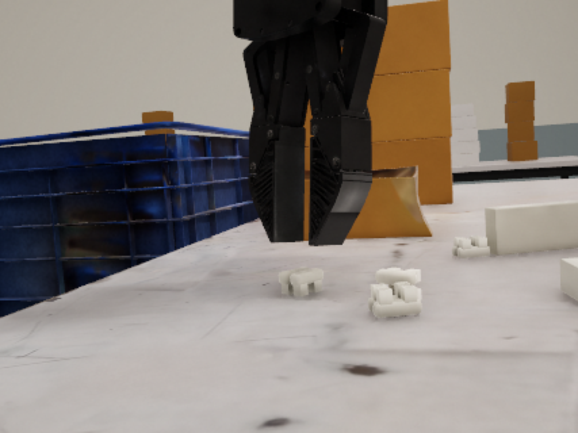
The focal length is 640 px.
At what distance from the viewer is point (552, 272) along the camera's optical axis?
403 millimetres

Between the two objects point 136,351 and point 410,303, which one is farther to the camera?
point 410,303

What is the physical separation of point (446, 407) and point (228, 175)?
33.27 inches

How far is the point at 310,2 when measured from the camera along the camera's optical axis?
34.9 centimetres

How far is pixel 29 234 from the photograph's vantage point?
2.840 ft

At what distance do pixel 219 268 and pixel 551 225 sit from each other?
254mm

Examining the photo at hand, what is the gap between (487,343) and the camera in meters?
0.266

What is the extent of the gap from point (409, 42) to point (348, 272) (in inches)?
23.66

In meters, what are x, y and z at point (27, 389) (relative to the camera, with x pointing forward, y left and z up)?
(0.246, 0.101, -0.067)

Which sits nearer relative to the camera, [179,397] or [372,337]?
[179,397]

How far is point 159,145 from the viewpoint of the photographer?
0.808 metres

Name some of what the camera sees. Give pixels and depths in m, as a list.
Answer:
- loose terminal block [381, 302]: 0.314 m

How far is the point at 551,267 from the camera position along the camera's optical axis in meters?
0.421

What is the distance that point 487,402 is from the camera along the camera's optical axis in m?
0.204

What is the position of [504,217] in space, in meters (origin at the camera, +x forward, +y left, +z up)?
(0.473, -0.159, 0.000)

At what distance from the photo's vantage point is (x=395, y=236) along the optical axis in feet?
2.019

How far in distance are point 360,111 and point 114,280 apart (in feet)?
0.771

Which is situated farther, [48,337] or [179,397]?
[48,337]
